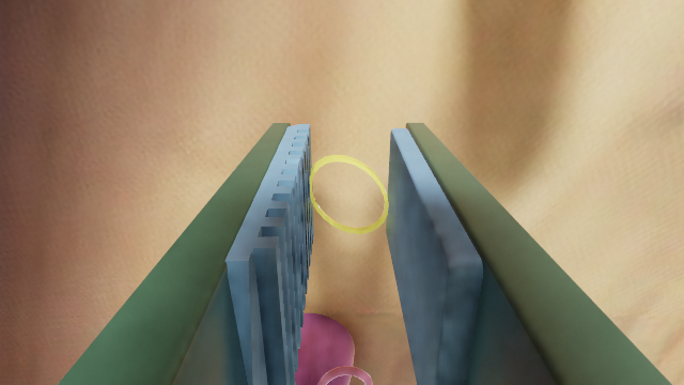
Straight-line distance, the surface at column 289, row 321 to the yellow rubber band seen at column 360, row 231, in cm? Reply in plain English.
3.8 cm or so.
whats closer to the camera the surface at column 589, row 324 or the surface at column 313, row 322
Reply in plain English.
The surface at column 589, row 324.
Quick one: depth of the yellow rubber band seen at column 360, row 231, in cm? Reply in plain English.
Roughly 8.1 cm.
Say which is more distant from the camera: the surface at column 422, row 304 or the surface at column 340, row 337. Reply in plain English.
The surface at column 340, row 337.
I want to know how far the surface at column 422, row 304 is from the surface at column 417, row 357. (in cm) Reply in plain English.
Approximately 0.8 cm.
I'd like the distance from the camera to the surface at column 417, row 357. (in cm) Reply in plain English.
Maybe 5.0 cm.
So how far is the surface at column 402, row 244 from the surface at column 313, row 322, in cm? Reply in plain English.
Approximately 10.0 cm.
